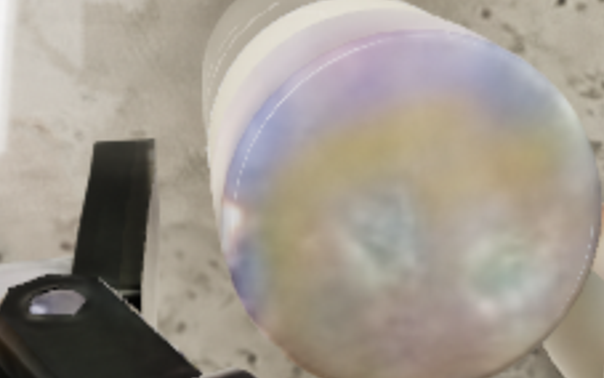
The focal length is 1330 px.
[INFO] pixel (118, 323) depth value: 114 mm
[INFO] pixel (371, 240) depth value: 157 mm
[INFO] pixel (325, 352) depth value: 160 mm
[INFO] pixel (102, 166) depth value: 149 mm
